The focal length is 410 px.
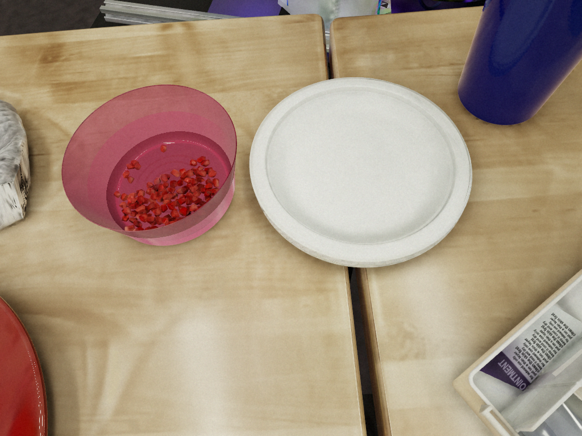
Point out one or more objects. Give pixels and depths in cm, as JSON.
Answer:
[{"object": "small red chunks", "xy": [141, 214], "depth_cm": 29.3}, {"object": "white plate", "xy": [359, 187], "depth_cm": 29.2}]

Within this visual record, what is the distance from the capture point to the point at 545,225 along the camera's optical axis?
0.939ft

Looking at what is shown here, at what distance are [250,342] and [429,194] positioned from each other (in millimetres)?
157

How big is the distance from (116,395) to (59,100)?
0.850ft

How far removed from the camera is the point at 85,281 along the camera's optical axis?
0.289 meters

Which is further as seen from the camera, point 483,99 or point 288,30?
point 288,30

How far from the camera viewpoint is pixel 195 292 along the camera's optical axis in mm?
280

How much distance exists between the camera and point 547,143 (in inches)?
12.38

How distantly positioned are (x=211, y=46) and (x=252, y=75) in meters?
0.055

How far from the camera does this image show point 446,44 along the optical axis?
1.197 feet

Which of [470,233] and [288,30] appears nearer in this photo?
[470,233]

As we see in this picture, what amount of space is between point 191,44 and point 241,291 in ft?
0.802

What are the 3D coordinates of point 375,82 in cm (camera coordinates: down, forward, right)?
(-10.5, 31.8, 6.6)

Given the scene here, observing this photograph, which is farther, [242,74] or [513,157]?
[242,74]

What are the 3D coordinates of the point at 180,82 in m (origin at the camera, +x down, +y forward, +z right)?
(-0.121, 0.365, -0.098)

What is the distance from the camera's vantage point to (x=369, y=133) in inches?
12.32

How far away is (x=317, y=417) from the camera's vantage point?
0.243 meters

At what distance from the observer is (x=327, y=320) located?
0.875ft
